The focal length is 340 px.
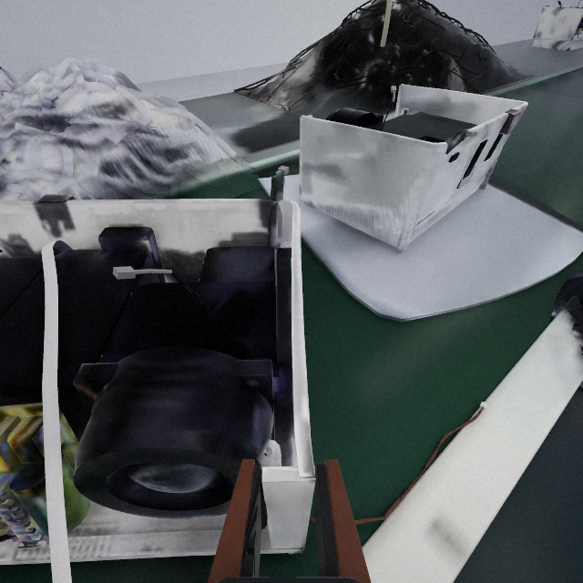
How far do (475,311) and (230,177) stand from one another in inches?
14.86

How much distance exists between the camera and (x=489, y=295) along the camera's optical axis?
13.41 inches

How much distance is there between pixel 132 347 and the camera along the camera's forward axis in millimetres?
163

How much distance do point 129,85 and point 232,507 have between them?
589 millimetres

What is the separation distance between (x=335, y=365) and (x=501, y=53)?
1.82 m

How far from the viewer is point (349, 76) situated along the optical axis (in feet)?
2.72

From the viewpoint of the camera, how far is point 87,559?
0.556 ft

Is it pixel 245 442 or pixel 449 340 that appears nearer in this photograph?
pixel 245 442

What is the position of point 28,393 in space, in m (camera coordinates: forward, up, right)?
(0.151, -0.045, -0.116)

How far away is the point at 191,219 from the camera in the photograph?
23.1 cm

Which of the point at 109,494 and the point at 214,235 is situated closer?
the point at 109,494

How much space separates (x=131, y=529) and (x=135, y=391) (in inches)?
4.31

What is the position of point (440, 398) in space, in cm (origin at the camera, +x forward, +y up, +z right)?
(26.1, -8.2, 11.4)

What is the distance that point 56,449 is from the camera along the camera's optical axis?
0.443 feet

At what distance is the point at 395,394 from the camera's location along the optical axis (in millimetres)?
263

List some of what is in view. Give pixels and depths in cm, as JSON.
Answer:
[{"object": "white flat cable", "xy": [50, 373], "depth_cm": 14.9}, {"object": "white housing", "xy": [450, 153], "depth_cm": 31.7}]

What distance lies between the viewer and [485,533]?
0.20m

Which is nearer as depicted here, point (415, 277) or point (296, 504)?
point (296, 504)
